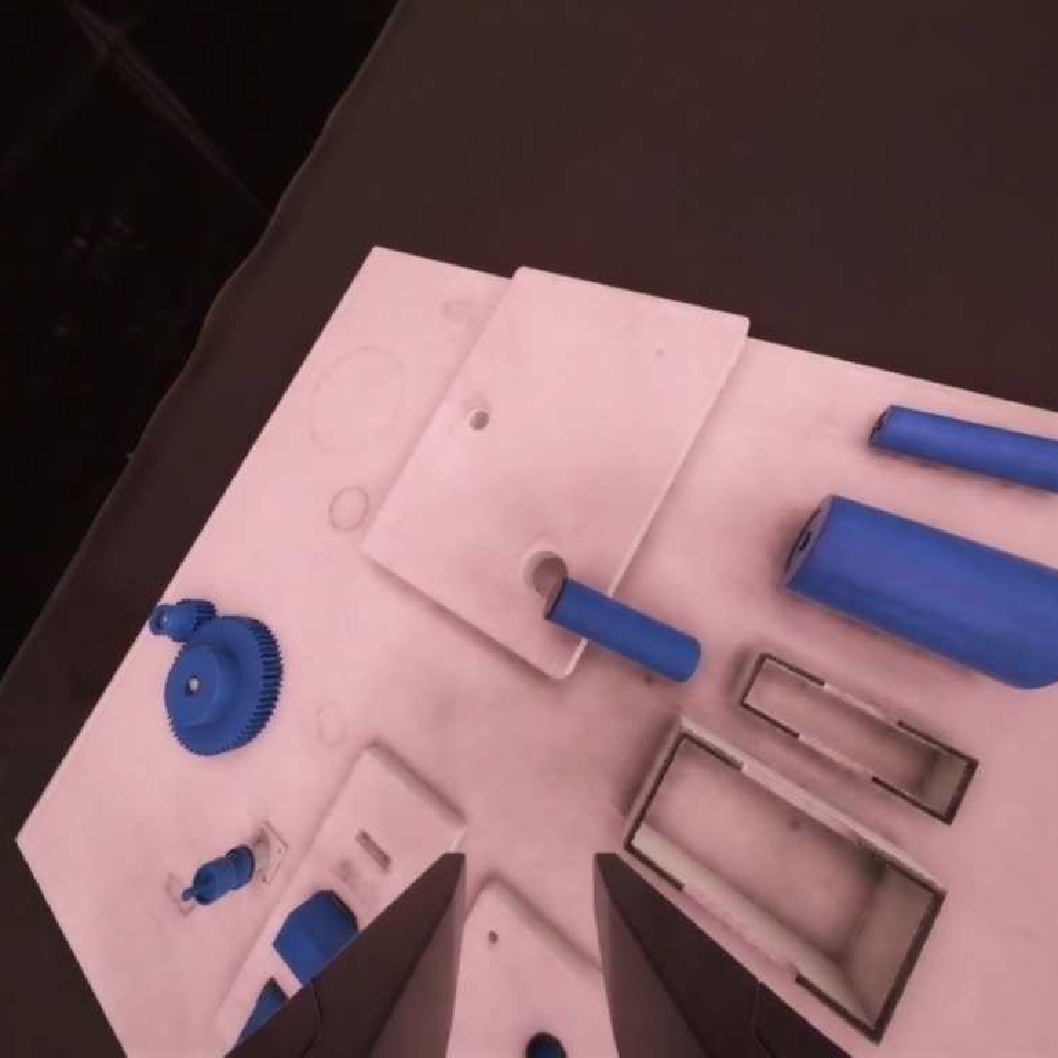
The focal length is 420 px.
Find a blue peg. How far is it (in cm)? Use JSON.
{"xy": [678, 659], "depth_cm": 13.3}
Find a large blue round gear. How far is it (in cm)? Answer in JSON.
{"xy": [247, 681], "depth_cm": 19.2}
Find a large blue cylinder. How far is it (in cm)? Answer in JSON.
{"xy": [894, 562], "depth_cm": 11.0}
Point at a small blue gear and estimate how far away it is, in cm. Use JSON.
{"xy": [182, 620], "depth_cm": 20.7}
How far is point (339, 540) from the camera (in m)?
0.21
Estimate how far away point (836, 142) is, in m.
0.18
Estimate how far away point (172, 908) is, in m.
0.19
